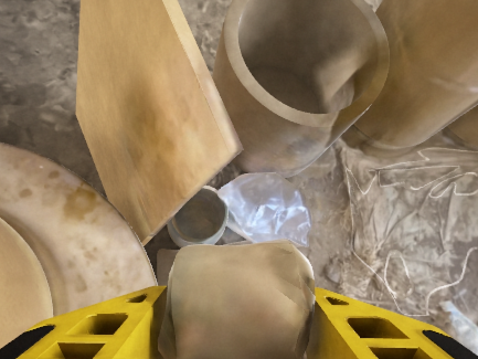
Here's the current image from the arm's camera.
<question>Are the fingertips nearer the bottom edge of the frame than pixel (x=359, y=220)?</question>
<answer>Yes.</answer>
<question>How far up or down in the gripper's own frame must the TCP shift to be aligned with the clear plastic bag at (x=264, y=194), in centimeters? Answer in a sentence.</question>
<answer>The up/down offset of the clear plastic bag at (x=264, y=194) from the tool axis, in the gripper's frame, is 12.1 cm down.</answer>
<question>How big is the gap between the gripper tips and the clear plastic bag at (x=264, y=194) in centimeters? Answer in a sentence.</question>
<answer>From the end effector fingertips to the clear plastic bag it is 36.8 cm.</answer>
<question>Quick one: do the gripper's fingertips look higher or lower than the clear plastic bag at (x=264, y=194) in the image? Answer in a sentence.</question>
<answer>The gripper's fingertips are lower in the image.</answer>
